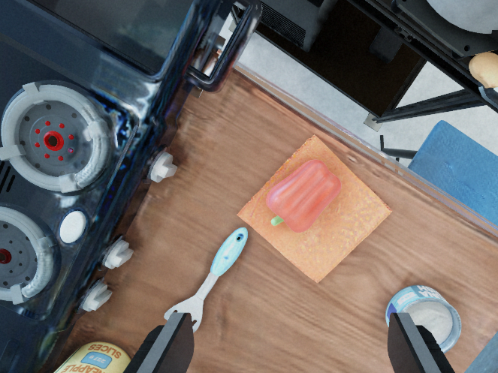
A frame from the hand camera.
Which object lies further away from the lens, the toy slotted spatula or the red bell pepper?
the toy slotted spatula
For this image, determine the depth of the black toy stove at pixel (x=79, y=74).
around 0.265 m
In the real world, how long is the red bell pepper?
around 0.068 m
